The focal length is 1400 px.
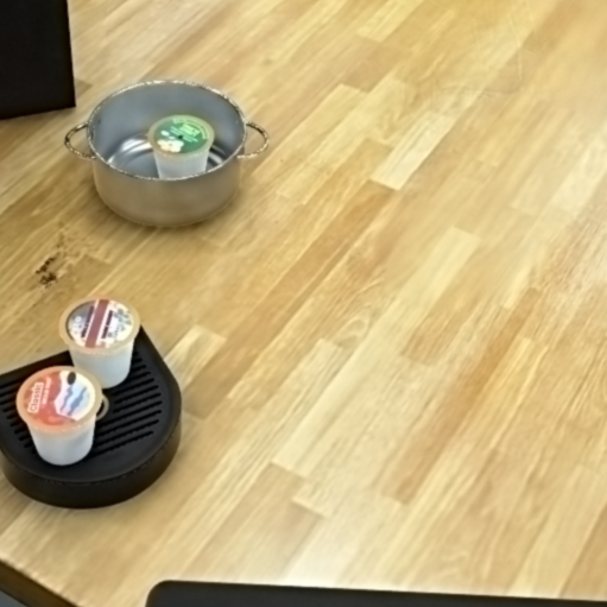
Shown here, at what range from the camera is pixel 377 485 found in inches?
35.65

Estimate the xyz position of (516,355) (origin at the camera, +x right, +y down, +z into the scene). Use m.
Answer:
(0.149, 0.036, 0.988)

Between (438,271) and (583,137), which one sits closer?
(438,271)

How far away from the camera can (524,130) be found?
3.823 feet

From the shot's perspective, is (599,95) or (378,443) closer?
(378,443)

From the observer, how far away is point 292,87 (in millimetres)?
1193

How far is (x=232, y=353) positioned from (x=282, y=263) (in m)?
0.10

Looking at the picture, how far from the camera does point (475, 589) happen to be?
85.5cm

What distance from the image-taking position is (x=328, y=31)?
125.3 cm

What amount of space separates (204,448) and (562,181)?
38.9 centimetres

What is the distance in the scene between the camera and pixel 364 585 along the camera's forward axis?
0.85 meters

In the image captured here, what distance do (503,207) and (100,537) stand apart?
42.1cm

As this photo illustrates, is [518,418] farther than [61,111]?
No

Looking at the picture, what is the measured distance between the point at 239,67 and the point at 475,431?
0.43 meters

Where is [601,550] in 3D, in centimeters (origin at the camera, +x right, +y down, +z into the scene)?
(18.4, 15.2, 87.8)

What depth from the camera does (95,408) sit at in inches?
33.26

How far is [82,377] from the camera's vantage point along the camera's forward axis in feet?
2.83
